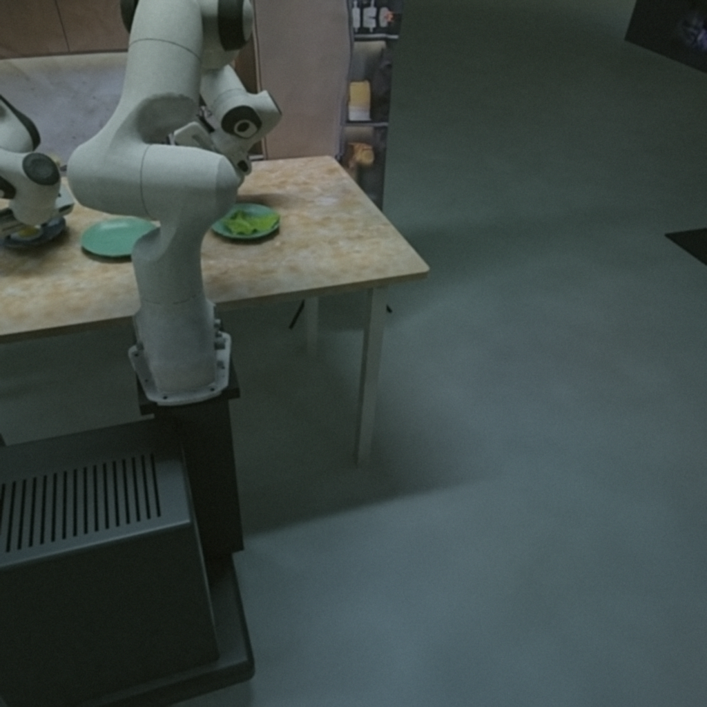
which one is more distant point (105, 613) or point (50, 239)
point (50, 239)

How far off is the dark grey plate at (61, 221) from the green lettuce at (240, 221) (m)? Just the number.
0.43

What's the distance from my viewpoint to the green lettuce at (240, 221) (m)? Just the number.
1.55

